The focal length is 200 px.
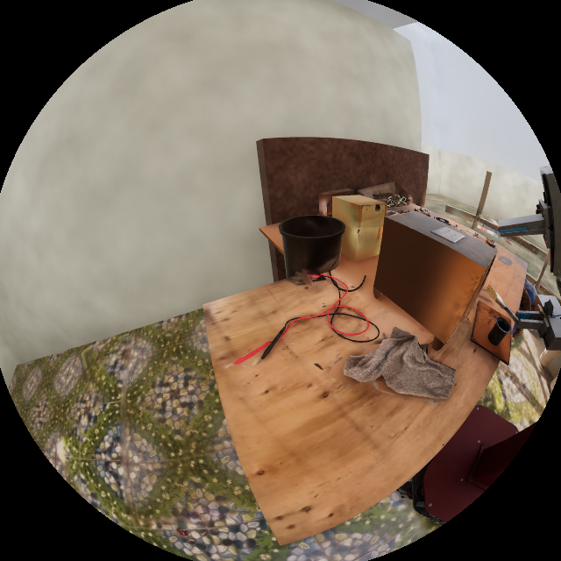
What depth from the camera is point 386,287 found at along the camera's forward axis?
0.477 meters

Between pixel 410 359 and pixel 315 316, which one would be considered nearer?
pixel 410 359

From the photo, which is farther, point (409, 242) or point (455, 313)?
point (409, 242)

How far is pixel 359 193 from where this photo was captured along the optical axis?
1.394 m

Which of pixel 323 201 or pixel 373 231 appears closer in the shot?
pixel 373 231

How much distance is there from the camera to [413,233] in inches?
13.69

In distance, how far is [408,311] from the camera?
1.379ft

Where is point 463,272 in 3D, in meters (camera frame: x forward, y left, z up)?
(0.260, -0.330, 0.015)

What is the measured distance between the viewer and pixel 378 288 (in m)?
0.508

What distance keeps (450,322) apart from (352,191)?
969mm

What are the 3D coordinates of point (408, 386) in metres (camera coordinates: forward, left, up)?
(0.301, -0.247, -0.205)

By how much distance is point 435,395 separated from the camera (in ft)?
0.892

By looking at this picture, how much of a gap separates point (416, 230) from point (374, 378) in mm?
309

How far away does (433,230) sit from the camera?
330 millimetres

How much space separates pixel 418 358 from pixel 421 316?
10.8 centimetres

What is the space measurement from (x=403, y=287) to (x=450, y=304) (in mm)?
131

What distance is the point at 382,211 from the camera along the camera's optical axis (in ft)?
2.053
